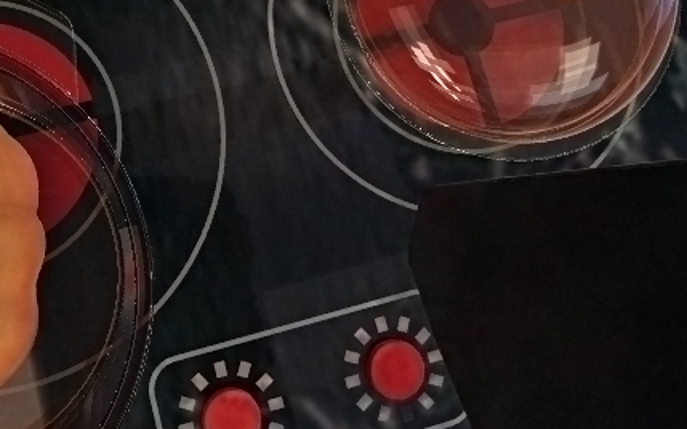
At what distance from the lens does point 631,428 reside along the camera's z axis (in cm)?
5.5

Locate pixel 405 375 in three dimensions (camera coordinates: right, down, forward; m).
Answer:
(0.011, 0.033, 0.164)

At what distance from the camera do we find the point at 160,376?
15.0 centimetres

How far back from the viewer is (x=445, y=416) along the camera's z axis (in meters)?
0.169

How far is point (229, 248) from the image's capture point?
0.509 ft

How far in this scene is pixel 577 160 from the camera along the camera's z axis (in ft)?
0.592

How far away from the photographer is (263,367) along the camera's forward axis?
0.515 ft

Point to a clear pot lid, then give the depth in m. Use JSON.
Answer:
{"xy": [534, 10], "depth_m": 0.159}

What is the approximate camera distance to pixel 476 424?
0.079 m

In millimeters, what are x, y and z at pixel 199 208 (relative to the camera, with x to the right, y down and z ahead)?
(-32, -1, 153)

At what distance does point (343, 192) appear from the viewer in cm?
16.3
